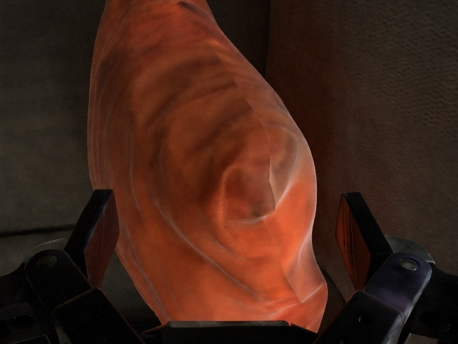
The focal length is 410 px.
Check whether the end effector's approach axis comes within 0.01m of pixel column 189, row 144. Yes or no? -> No
What is the current distance between the fingertips and pixel column 236, row 308? -> Close to 0.134m.
distance gripper fingertips→pixel column 165, row 6? -> roughly 0.192m
How deep is pixel column 189, row 144 relative to the fingertips, in the gripper's pointing direction? -> Approx. 0.053m.
